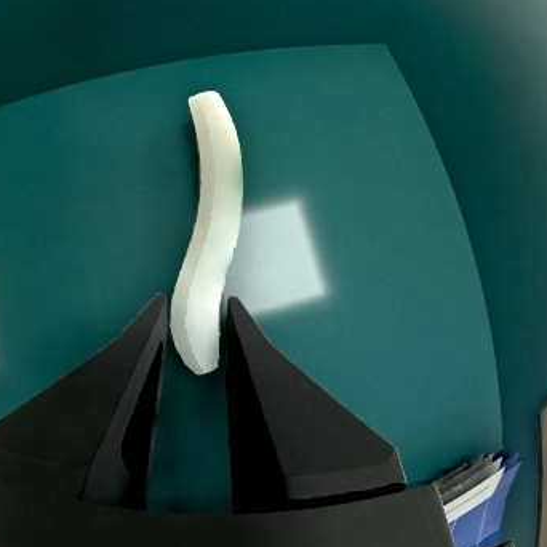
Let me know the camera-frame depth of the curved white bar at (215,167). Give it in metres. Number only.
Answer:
0.120
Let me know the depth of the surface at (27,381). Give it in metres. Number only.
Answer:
0.113
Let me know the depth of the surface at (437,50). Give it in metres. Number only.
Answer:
0.180
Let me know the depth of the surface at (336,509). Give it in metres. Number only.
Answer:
0.041
